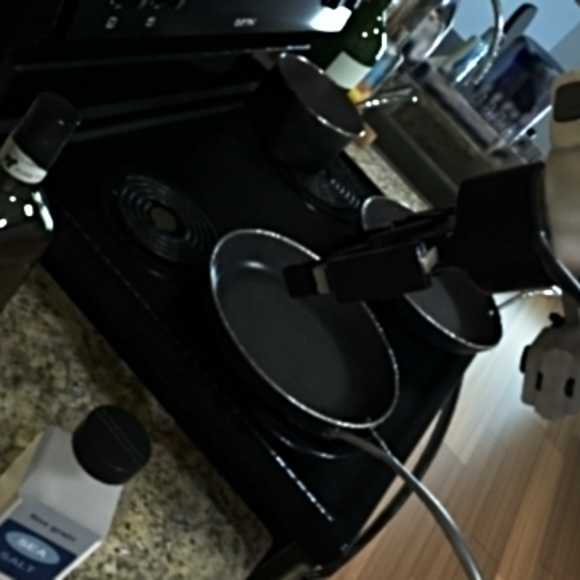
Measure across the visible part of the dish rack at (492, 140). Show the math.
Physical span ≈ 11.2 cm
Edge pixels: (462, 132), (492, 103)
Span in pixels = √((492 − 462)² + (132 − 103)²) = 42 px
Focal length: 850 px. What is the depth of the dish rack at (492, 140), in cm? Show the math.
Depth = focal length × physical span ÷ span in pixels = 850 × 11.2 ÷ 42 = 226.7 cm
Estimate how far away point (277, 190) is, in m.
1.265
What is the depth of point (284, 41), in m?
1.413
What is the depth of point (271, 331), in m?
0.987
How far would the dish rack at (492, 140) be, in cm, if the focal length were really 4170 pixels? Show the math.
Depth = focal length × physical span ÷ span in pixels = 4170 × 11.2 ÷ 42 = 1112.0 cm
